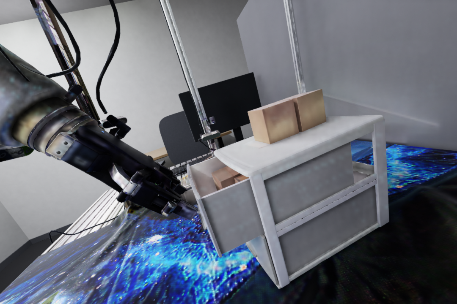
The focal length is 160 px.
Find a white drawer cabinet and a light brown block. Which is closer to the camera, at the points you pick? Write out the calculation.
White drawer cabinet: at (298, 204), depth ≈ 23.4 cm
Light brown block: at (273, 127), depth ≈ 26.9 cm
Depths: 23.4 < 26.9
Answer: white drawer cabinet
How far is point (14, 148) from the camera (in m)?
0.230
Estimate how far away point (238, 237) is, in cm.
21.9
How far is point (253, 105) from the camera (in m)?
1.164
